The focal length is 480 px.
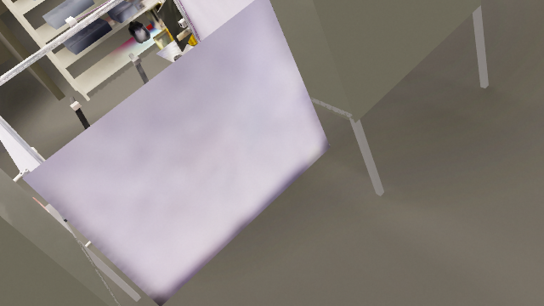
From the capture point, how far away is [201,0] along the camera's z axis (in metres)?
2.720

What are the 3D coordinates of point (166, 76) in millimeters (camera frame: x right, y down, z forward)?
(-432, -311, 1974)

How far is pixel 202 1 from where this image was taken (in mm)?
2709

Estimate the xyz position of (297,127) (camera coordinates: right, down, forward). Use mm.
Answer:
(131, -136, 2533)

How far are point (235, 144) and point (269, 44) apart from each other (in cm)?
49.4

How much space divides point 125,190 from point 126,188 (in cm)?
1.2

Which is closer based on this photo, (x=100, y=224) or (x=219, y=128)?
(x=100, y=224)

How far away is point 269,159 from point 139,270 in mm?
827

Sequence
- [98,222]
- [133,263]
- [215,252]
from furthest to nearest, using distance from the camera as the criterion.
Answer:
[215,252] → [133,263] → [98,222]

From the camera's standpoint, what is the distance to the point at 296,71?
2.391 metres

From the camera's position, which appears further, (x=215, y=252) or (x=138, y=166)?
(x=215, y=252)

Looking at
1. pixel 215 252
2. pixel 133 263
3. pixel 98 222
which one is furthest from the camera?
pixel 215 252

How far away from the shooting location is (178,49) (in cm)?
334.7

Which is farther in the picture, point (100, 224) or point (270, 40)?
point (270, 40)

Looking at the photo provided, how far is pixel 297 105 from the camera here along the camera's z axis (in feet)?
8.129

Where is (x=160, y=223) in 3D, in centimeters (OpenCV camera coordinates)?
(-51.4, 32.6, 222.2)

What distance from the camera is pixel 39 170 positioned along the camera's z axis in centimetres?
179.8

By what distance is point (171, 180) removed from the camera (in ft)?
7.128

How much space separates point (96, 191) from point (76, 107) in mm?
1624

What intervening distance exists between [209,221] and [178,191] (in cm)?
27.2

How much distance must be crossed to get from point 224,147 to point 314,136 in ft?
1.885

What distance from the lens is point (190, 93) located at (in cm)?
207.3

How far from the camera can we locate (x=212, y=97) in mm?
2145
